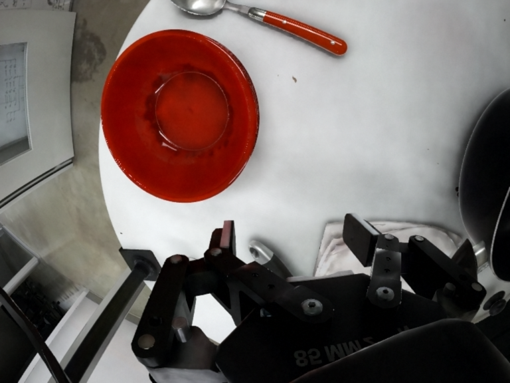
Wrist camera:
Query: Compute the distance between the fingertips and the spoon seen at (x=339, y=46). [mm]
Result: Approximately 171 millimetres.
Query: pointing at the spot at pixel (x=169, y=46): required horizontal and vertical move
[mm]
Result: 98 millimetres left and 143 millimetres up.
Query: How much left-right adjustment before the fingers are lined up with the red bowl seen at (x=202, y=108)? [mm]
Result: 72 millimetres left.
Query: What move in the gripper's own frame would carry the fingertips to the spot at pixel (x=257, y=12)? [mm]
Result: 17 millimetres left, 181 millimetres up and 80 millimetres forward.
Query: aim check on the spot at pixel (x=335, y=189), tolerance 40 millimetres
Answer yes or no.
Result: No.
Query: How far forward of the tool tip is the red bowl seen at (x=202, y=108), along the tool axis? [mm]
Result: Approximately 102 millimetres.
Query: How much further along its pointing direction must the tool tip go to reach the level of the spot at pixel (x=335, y=189)? [mm]
Result: Approximately 103 millimetres.
